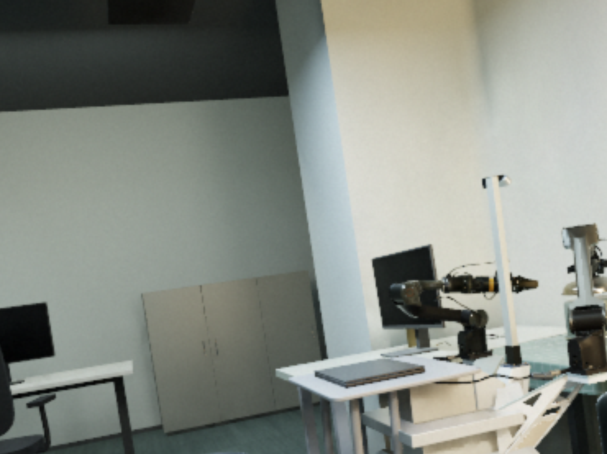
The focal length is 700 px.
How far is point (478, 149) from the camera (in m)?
3.361
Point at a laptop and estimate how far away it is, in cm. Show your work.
Position in the image: (351, 379)
Opposite edges: (326, 380), (414, 363)
Size in the image = sqrt((414 - 326)**2 + (380 - 363)**2) = 90 px
True size ~ 24.8 cm
Distance = focal length * true size / size in the image = 700 * 24.8 / 90 = 192.9 cm
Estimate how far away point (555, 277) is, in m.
3.013
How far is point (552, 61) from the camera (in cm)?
281.9
